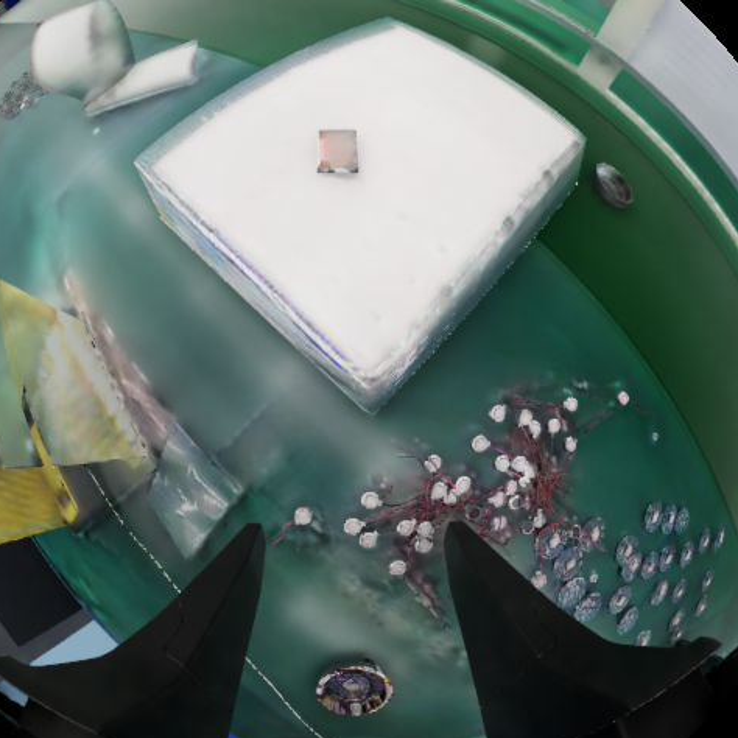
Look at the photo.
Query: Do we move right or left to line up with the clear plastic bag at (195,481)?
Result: left
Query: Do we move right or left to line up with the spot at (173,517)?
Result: left
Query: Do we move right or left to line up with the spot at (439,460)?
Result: right
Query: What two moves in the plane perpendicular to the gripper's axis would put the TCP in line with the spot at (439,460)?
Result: right by 4.0 cm; down by 1.2 cm
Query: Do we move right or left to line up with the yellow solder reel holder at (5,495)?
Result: left
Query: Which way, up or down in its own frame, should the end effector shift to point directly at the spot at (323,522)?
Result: down
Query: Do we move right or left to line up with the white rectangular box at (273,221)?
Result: left
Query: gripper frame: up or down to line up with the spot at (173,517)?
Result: down
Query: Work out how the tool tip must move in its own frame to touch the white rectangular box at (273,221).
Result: left by 3.2 cm; up by 8.8 cm; forward by 7.6 cm
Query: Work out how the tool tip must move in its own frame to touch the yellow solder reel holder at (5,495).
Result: left by 17.1 cm; down by 1.7 cm; forward by 0.8 cm
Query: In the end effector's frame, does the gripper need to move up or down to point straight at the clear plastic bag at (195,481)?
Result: down
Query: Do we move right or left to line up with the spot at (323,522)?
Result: left
